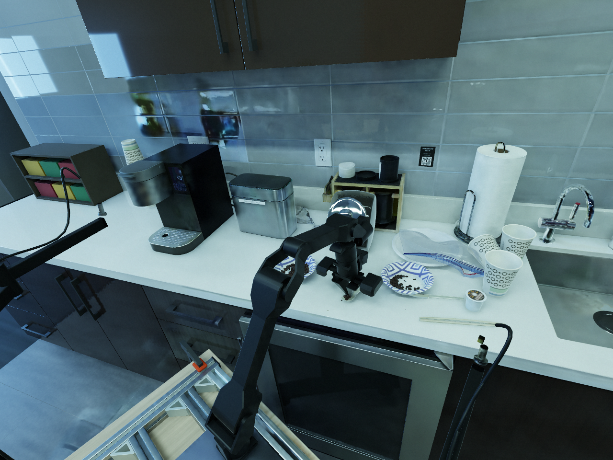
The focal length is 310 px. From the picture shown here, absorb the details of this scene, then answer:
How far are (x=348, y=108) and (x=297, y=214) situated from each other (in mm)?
485

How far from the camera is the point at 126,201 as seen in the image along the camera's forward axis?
1667mm

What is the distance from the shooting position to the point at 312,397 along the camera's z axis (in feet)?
3.489

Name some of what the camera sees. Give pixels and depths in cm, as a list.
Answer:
- drawer [28, 324]: 179.9 cm
- clear zip bag [465, 265]: 91.5 cm
- drip tray [190, 242]: 118.7 cm
- coffee machine [185, 192]: 116.0 cm
- paper cup [499, 263]: 89.3 cm
- black cylinder [389, 163]: 109.3 cm

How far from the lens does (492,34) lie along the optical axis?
2.969 ft

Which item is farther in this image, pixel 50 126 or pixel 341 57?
pixel 50 126

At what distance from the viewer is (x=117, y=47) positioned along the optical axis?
972 mm

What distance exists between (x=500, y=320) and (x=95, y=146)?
1.932 meters

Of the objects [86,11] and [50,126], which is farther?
[50,126]

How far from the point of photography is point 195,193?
1176 millimetres

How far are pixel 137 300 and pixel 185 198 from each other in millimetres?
444

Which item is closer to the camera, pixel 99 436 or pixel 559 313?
pixel 99 436

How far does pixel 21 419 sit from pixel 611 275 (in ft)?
8.709

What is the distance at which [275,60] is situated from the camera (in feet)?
2.727

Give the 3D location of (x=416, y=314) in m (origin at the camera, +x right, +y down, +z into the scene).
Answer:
(0.303, 0.232, 0.851)

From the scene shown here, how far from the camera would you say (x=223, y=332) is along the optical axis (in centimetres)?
111.6

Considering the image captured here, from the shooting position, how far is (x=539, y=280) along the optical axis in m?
1.130

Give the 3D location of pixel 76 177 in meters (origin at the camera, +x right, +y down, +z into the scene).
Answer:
(-1.191, -0.271, 1.599)
